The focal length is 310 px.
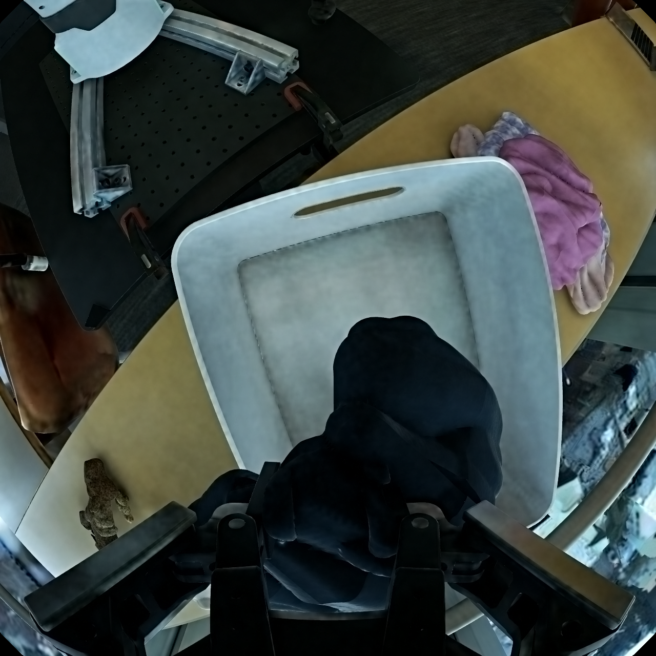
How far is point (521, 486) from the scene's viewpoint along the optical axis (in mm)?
299

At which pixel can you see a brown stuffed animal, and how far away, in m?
[94,477], 0.344 m

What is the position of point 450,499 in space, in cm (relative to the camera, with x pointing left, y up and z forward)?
(-4.6, -6.4, 9.7)

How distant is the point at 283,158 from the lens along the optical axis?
0.334 m

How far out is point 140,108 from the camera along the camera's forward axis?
0.994 ft

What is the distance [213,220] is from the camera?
199 millimetres

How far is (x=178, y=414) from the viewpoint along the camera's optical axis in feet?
1.234

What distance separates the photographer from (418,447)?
0.104 m

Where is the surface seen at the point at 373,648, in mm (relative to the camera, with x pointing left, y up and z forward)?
(-9, -64, 37)

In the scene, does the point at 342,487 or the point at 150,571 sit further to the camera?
the point at 342,487

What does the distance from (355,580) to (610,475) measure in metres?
0.395

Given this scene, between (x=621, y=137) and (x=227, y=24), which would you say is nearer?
(x=227, y=24)

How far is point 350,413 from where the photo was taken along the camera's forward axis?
0.358 feet

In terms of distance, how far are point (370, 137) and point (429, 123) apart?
9.1 centimetres

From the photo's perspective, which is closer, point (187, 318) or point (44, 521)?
point (187, 318)

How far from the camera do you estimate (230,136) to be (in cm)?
31.6

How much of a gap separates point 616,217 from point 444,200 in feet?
1.379

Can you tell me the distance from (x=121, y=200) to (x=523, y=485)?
63.1 centimetres
